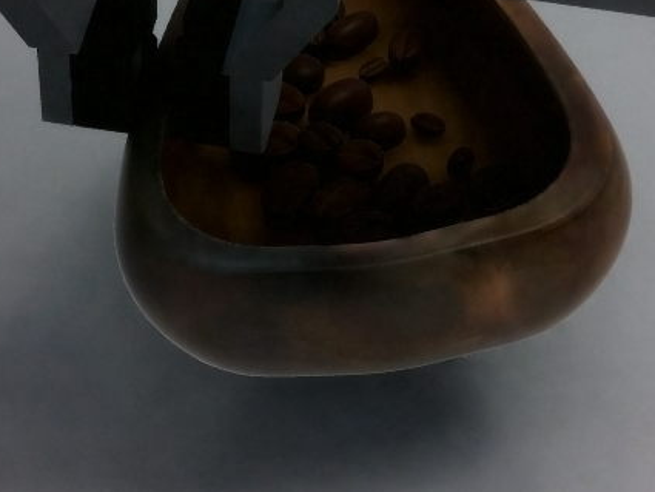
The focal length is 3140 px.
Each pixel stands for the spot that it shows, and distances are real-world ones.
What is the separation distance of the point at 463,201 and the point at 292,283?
0.129 ft

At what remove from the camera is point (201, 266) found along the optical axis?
1.469ft

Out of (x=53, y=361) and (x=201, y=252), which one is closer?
(x=201, y=252)

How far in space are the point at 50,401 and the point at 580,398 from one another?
0.085 m

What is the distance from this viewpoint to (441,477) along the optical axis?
485 millimetres

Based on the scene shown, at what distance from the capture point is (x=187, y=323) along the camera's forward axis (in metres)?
0.453

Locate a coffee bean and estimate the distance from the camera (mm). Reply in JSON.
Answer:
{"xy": [344, 196], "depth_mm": 478}

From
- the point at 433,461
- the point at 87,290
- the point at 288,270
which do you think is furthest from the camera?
the point at 87,290

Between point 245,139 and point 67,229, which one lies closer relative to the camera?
point 245,139

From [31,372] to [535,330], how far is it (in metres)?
0.092

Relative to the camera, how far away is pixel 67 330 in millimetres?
516

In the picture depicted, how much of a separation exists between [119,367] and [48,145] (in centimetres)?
5.5

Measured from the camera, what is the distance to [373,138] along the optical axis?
489 millimetres

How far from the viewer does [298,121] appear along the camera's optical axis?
496mm

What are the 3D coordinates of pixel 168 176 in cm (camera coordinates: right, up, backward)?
(-2.4, 1.1, -48.3)

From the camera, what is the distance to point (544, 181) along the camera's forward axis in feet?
1.583

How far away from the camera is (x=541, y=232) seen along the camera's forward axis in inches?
17.63

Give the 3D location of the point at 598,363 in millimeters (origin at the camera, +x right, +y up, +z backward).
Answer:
(43, -19, -500)
